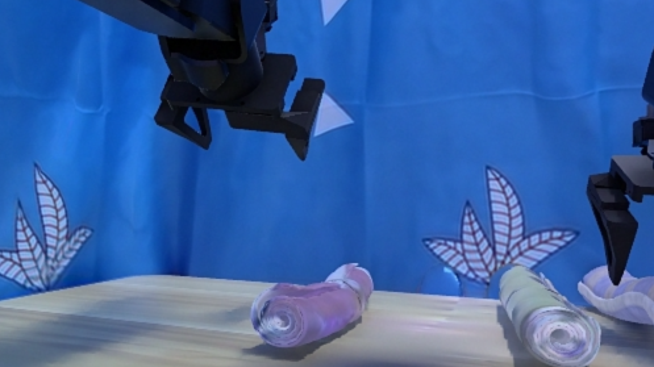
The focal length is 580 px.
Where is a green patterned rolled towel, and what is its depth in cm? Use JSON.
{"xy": [534, 301], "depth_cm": 39.6}
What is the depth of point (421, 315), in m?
0.525
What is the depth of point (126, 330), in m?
0.437
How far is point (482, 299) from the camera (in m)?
0.622
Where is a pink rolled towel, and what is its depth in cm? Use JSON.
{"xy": [352, 287], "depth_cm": 48.2}
